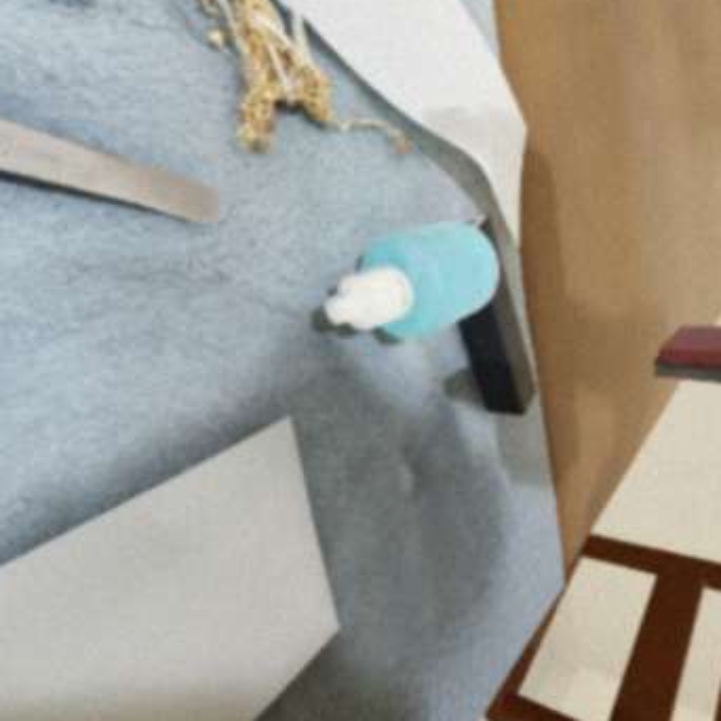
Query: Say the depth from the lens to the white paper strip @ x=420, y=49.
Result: Looking through the camera, the white paper strip @ x=420, y=49 is about 21.6 cm away.
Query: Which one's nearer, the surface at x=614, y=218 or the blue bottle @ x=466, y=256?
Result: In the depth comparison of the surface at x=614, y=218 and the blue bottle @ x=466, y=256, the closer one is the blue bottle @ x=466, y=256.
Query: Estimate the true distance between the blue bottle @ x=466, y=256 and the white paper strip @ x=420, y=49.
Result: The estimated distance from the white paper strip @ x=420, y=49 to the blue bottle @ x=466, y=256 is 8.6 cm.
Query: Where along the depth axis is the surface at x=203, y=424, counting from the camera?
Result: The camera is separated from the surface at x=203, y=424 by 15.5 cm.
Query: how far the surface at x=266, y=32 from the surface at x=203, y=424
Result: Taking depth into account, the surface at x=266, y=32 and the surface at x=203, y=424 are 11.3 cm apart.
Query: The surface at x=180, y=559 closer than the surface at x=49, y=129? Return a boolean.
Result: false
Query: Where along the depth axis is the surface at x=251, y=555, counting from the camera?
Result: The scene depth at the surface at x=251, y=555 is 16.7 cm.
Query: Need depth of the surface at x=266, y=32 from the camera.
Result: The range from the camera to the surface at x=266, y=32 is 16.3 cm.
